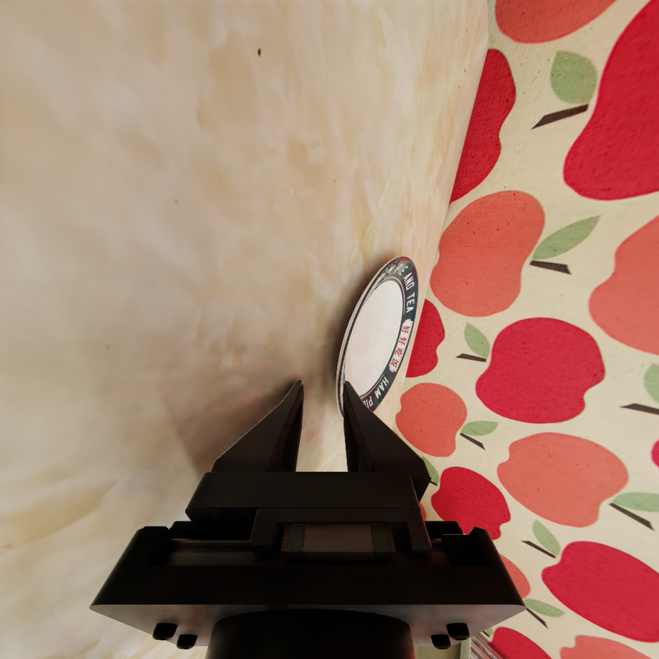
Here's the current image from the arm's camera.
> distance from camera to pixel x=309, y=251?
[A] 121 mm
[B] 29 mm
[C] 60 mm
[A]
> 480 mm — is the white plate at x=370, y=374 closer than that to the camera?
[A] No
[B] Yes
[B]
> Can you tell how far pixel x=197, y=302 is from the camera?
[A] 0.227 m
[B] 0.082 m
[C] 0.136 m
[B]
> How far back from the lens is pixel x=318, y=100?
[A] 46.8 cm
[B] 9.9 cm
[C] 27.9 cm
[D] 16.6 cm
[B]
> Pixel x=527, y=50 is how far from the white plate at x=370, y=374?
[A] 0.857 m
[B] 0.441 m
[B]
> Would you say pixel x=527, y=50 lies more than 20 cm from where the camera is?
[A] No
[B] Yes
[B]
